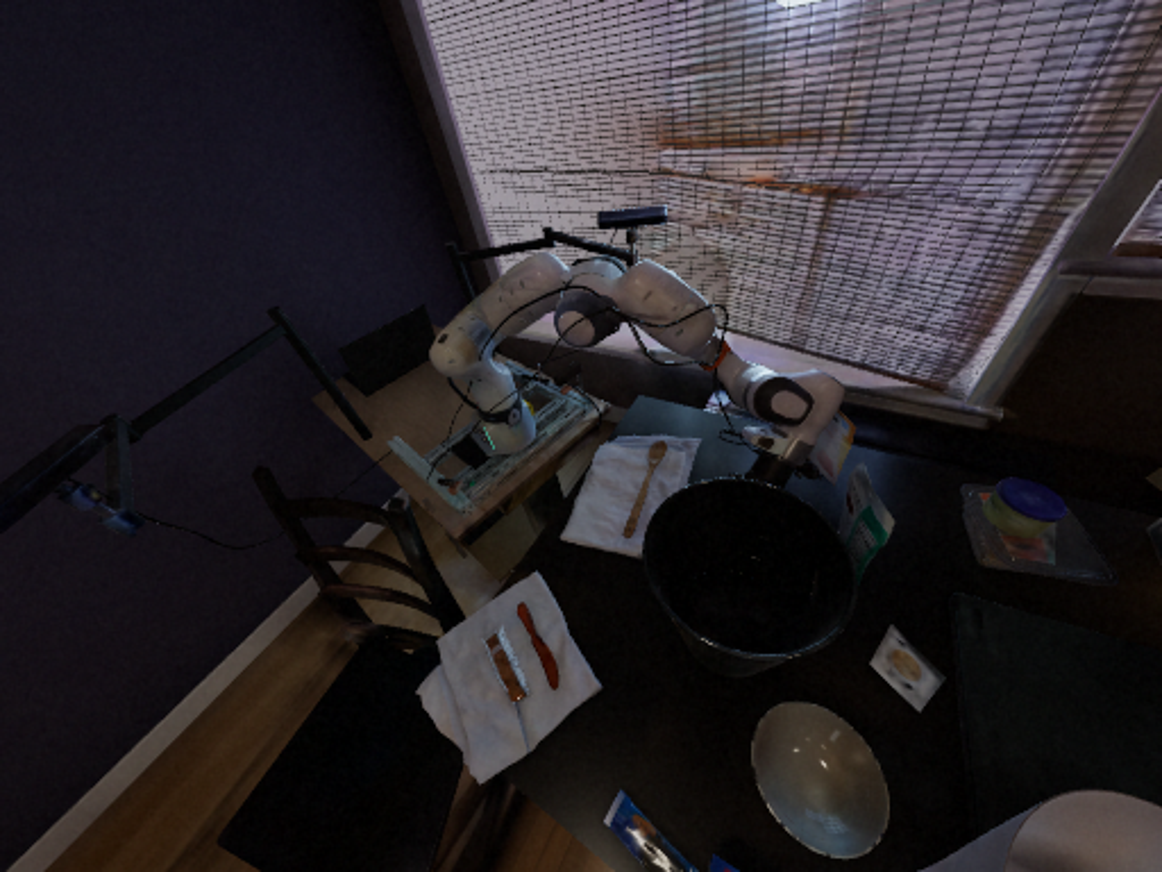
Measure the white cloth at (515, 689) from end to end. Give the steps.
Real span: about 26.2 cm
Edge pixels: (466, 619), (546, 734)
Span in the image = sqrt((546 - 466)^2 + (734 - 619)^2) = 140 px
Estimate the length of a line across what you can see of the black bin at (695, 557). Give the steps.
Real span: about 27.5 cm
Edge pixels: (705, 481), (793, 658)
Span in the image = sqrt((793 - 705)^2 + (658 - 481)^2) = 198 px
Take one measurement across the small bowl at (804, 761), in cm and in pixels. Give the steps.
Real span: about 16.6 cm
Edge pixels: (767, 806), (873, 753)
Span in the image = sqrt((873 - 767)^2 + (806 - 753)^2) = 119 px
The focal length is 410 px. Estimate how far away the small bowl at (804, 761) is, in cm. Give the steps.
Distance = focal length * real span / span in the image = 410 * 16.6 / 119 = 57.2 cm
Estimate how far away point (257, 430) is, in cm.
148.7
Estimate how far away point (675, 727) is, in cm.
67.3
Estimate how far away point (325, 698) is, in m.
1.090
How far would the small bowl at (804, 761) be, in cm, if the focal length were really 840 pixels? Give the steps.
Distance = focal length * real span / span in the image = 840 * 16.6 / 119 = 117.2 cm
